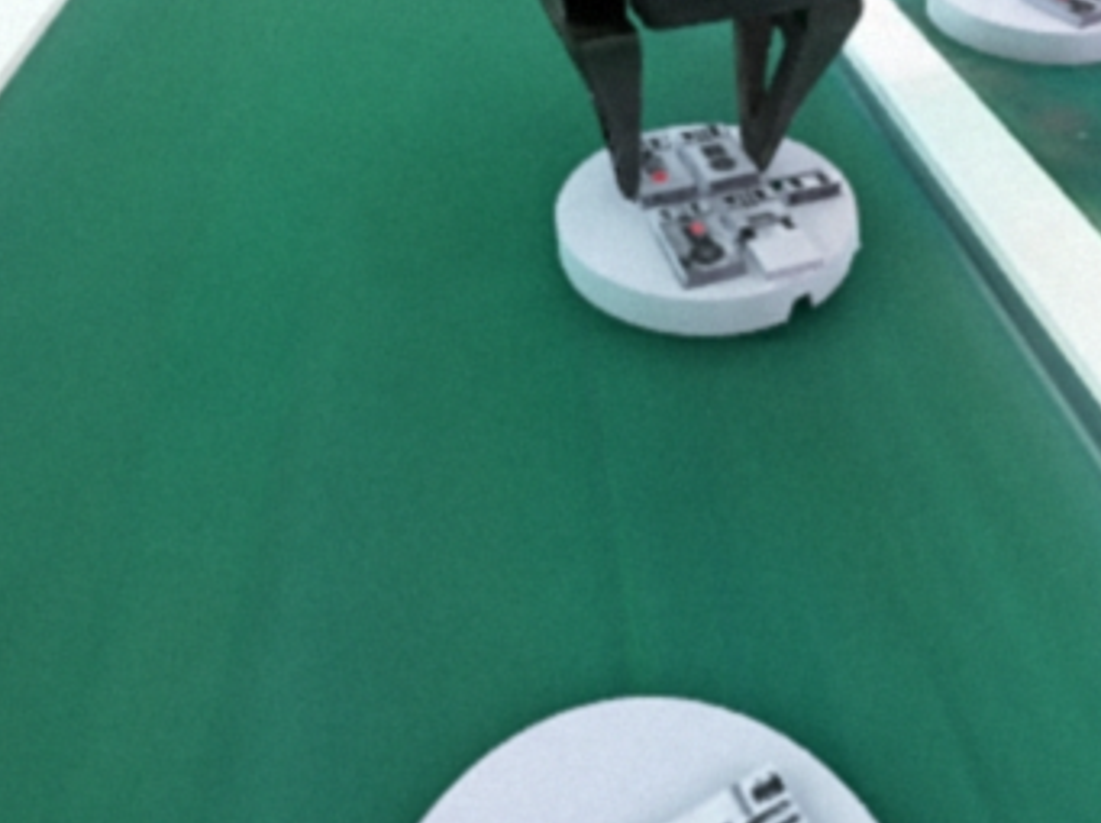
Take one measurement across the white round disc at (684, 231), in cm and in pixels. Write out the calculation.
Actual size ≈ 10.2 cm
Edge pixels: (558, 240), (858, 220)
Size in the image = √((858 − 558)² + (240 − 220)²) = 301 px
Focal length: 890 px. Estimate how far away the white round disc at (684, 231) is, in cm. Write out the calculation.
Depth = focal length × actual size / size in the image = 890 × 10.2 / 301 = 30.2 cm
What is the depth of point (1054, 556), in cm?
23.2
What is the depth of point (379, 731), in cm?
20.3
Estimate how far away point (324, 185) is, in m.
0.364
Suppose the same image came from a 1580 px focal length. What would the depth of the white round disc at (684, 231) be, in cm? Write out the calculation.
Depth = focal length × actual size / size in the image = 1580 × 10.2 / 301 = 53.5 cm
